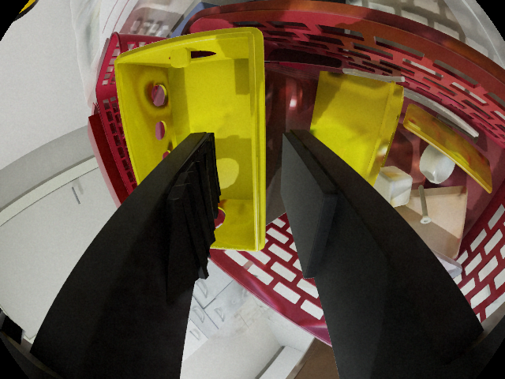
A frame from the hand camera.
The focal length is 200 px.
Input: Which way in the onboard image, up or down, gets the tool pointing at the plastic bag at (86, 78)? Format: JSON
Output: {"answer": "up"}
Input: What is the two-direction offset between the gripper axis and the red basket at (100, 91)? Measure in cm. Format: JSON Positive means right and up.
Output: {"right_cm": -24.4, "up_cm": 5.2}
Input: Tell me how the hand must move, in its own frame, to be at pixel (337, 131). Measure in cm. Format: JSON Use signs: + is right and up and forward.
Output: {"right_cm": 4.3, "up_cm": 1.2, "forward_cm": 1.4}
Input: If the hand keeps moving straight where it points, how far until the fingertips are level with the red basket at (100, 91)? Measure in cm. Format: JSON
Output: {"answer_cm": 22.2}
